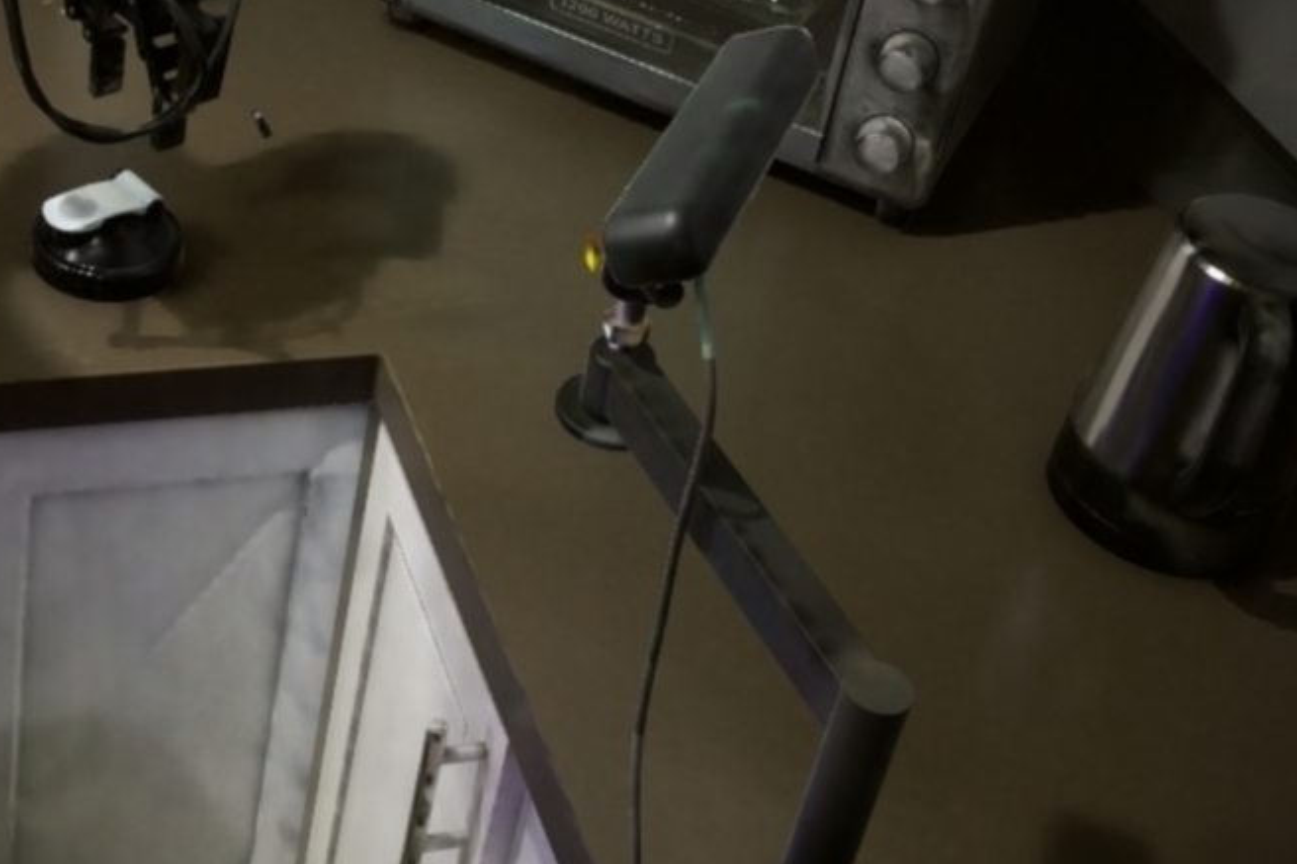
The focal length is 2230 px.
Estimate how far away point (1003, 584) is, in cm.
129.9
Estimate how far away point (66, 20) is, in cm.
164.3
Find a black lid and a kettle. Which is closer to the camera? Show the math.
Black lid: pixel (99, 261), depth ≈ 137.8 cm
Kettle: pixel (1244, 335), depth ≈ 121.6 cm
Depths: 121.6 < 137.8
Closer: kettle
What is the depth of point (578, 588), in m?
1.244
